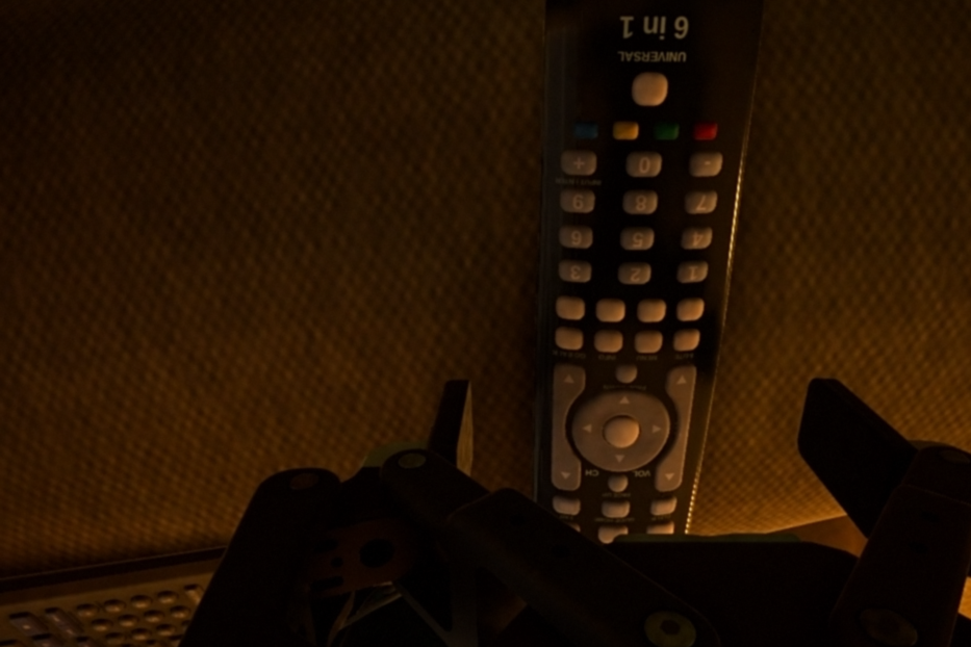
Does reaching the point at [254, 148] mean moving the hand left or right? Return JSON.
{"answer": "left"}
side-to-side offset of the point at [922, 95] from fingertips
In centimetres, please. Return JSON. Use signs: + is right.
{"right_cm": 8.3}
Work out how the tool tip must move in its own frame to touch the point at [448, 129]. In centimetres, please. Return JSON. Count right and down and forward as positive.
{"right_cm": -5.1, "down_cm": -6.8, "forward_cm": 3.1}
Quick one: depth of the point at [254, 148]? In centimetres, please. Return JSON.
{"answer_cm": 17.9}
